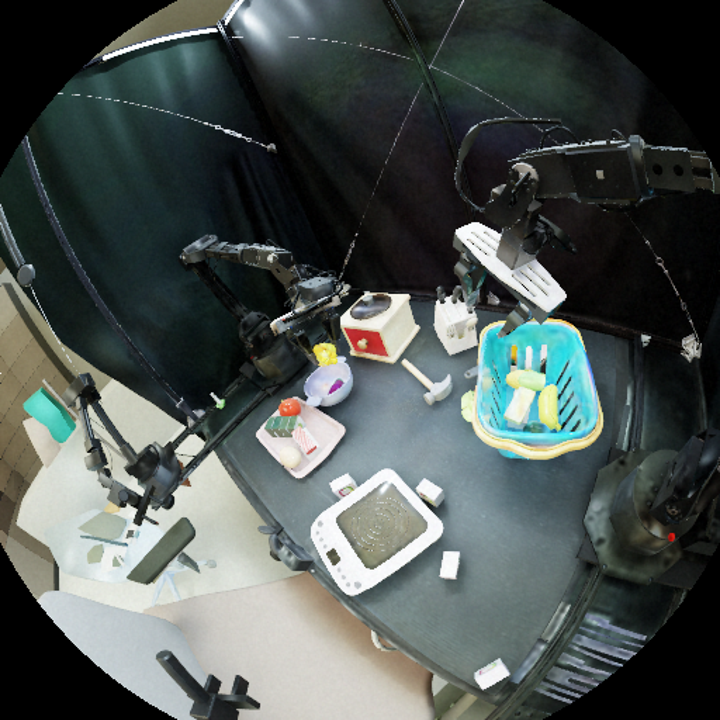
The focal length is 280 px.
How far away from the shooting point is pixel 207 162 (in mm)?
615

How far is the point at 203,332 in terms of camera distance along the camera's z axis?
0.786 m

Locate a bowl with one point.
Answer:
(322, 383)

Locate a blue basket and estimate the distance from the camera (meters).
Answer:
(506, 440), 0.306 meters

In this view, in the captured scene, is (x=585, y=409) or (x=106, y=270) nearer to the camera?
(x=585, y=409)

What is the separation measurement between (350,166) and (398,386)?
63.3 centimetres

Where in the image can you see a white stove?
(387, 508)

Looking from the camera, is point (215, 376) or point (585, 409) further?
point (215, 376)

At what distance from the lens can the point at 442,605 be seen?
0.266m

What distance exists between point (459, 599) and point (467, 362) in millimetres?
480

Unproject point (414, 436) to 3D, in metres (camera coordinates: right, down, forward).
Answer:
(0.103, 0.146, 0.510)

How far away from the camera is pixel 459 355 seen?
2.056 feet

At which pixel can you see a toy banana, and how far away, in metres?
(549, 411), 0.391 metres

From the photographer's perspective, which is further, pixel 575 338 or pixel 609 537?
pixel 575 338

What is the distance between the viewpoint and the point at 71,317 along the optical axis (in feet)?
1.557

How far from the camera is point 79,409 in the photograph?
16.49 inches

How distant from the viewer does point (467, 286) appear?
1.130 feet

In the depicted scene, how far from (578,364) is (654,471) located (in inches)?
8.45

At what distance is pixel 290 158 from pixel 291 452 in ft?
3.044

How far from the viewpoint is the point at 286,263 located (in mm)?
535

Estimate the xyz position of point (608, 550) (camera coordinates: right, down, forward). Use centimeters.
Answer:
(32.7, 25.1, 19.6)
